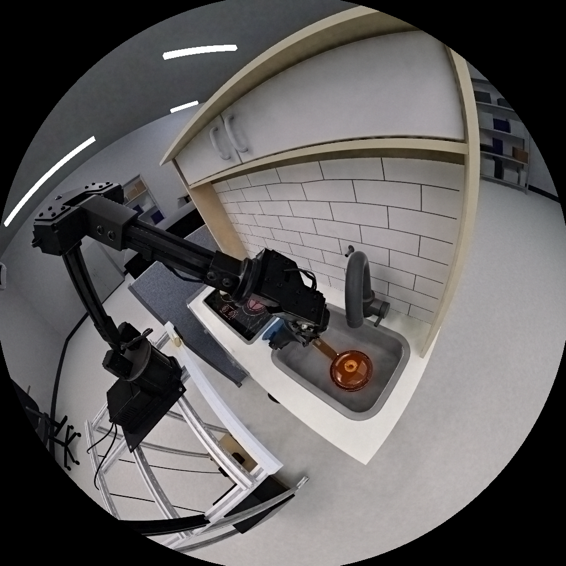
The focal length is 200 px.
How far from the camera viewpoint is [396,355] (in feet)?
1.117

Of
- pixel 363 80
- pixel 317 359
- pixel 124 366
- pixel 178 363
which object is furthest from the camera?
pixel 317 359

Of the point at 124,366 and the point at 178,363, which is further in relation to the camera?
the point at 178,363

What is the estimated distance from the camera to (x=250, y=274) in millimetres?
165

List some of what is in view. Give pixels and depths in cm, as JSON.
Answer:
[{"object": "cupboard door", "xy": [285, 115], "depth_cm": 16.6}, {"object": "round translucent amber cookware", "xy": [360, 369], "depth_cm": 32.7}, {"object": "tap spout", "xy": [355, 263], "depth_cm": 24.5}]

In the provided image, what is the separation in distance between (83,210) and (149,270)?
0.631 m

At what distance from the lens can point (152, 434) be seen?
90.3cm

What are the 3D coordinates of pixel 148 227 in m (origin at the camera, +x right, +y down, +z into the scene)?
(-0.118, -0.049, 0.142)

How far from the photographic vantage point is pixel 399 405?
0.769 feet

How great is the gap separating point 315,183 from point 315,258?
0.183 meters

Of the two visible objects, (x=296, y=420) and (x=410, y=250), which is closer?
(x=410, y=250)

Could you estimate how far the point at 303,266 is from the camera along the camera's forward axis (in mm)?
501

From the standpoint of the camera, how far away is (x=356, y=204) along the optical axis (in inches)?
10.63

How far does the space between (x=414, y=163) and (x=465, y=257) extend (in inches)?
4.75

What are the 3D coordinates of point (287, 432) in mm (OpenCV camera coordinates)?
(23, 737, 789)

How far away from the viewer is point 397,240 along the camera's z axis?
25.9 cm

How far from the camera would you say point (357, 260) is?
0.249m

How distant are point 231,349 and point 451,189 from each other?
0.496m
